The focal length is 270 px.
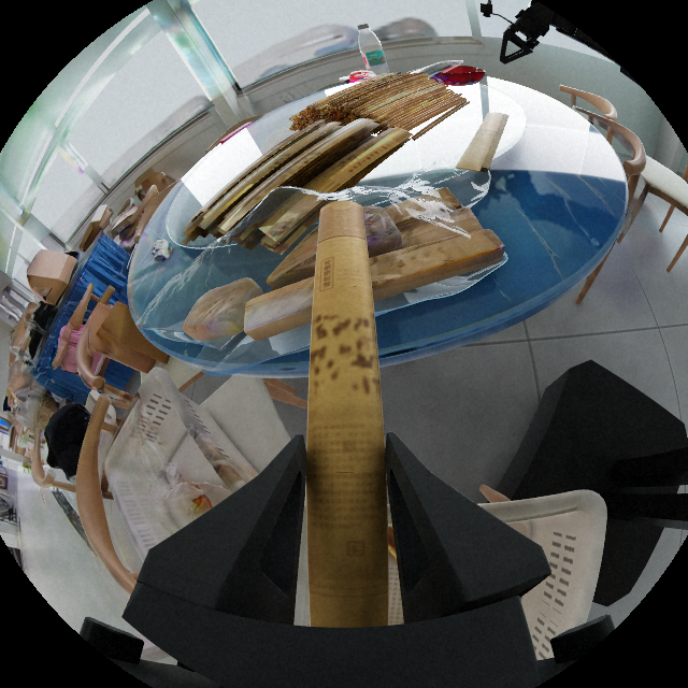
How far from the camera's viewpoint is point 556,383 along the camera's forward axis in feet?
2.131

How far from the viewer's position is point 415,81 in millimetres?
379

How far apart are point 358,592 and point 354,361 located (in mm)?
100

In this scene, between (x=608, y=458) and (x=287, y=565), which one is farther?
(x=608, y=458)

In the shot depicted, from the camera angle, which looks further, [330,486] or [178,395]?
[178,395]

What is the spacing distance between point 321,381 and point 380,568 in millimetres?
85

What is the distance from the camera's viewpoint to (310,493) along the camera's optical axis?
9.8 centimetres

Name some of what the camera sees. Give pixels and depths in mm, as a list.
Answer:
- long golden-brown package (459, 256): 217 mm
- long yellow-brown packet (342, 586): 75 mm

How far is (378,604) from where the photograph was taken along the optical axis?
0.234ft

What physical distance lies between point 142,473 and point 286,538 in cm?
77.8

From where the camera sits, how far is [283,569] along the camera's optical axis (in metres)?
0.068

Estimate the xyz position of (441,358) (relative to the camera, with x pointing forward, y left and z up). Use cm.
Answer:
(97.3, -36.5, -5.4)

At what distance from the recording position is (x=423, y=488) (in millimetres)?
61

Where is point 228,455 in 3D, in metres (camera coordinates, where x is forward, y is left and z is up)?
(0.490, 0.237, -0.228)

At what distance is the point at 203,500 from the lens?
480 mm

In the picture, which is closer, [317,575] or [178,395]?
[317,575]

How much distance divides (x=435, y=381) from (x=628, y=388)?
68.7cm

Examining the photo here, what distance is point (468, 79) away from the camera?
1.394 ft
